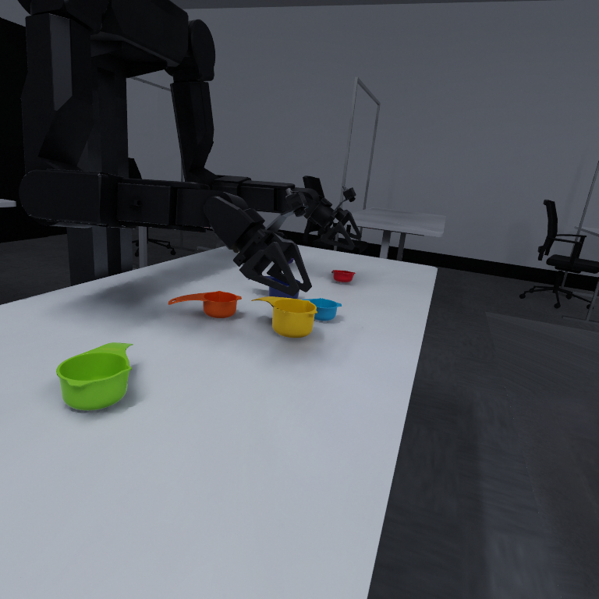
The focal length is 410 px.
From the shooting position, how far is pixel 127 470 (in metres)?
0.404

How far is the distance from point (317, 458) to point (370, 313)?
531 millimetres

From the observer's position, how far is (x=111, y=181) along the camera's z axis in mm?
673

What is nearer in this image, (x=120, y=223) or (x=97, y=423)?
(x=97, y=423)

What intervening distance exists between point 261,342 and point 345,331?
0.182 meters

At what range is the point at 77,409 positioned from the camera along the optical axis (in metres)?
0.490

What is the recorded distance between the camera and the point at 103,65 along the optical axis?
91.9 cm

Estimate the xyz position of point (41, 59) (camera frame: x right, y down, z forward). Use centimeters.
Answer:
(-42.3, -39.4, 67.5)

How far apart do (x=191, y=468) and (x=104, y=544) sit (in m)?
0.103

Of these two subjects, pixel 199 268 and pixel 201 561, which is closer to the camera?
pixel 201 561

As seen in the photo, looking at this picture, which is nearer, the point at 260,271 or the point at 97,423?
the point at 97,423

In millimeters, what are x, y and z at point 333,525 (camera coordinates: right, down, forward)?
(30, 201, 366)

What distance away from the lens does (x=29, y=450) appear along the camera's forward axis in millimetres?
418

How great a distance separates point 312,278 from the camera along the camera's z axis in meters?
1.204

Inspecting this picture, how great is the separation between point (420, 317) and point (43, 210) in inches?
30.78

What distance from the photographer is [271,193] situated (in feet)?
3.690

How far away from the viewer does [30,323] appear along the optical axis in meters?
0.712
